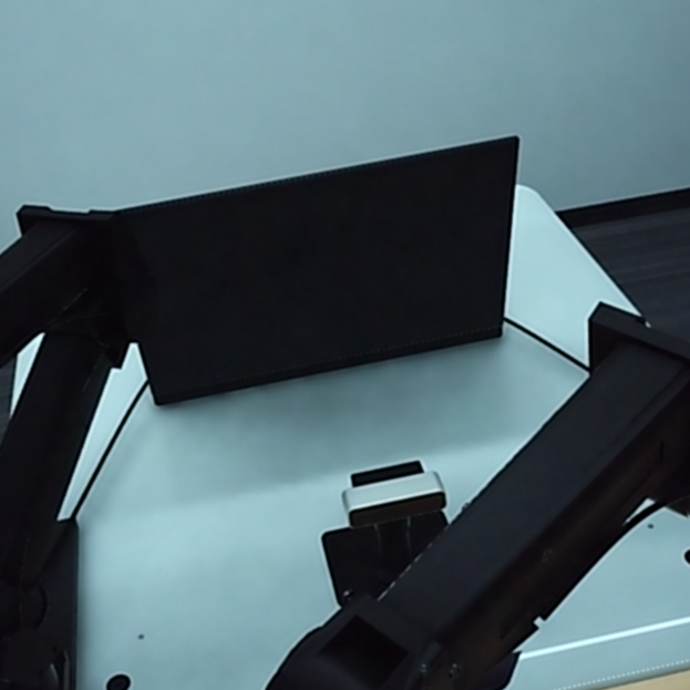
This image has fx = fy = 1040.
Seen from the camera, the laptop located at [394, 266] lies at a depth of 102 cm.
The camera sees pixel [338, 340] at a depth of 108 cm.
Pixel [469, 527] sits 44 cm from the camera.
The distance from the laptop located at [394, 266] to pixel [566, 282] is 28 cm.
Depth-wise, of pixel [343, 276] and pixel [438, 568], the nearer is pixel [438, 568].
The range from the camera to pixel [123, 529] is 95 cm.
